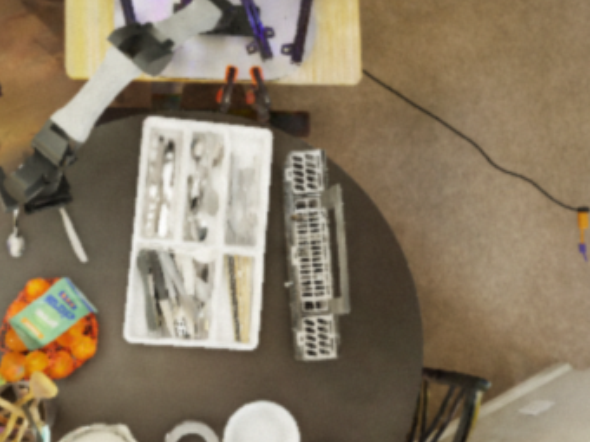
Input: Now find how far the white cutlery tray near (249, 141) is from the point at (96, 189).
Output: About 0.36 meters.
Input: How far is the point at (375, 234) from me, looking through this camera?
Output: About 1.95 meters.
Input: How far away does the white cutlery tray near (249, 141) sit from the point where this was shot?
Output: About 1.93 meters.
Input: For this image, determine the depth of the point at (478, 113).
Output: About 2.83 meters.
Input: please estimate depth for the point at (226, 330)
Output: About 1.86 meters.
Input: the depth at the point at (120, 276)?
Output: About 1.84 meters.
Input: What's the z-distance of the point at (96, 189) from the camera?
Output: About 1.86 meters.
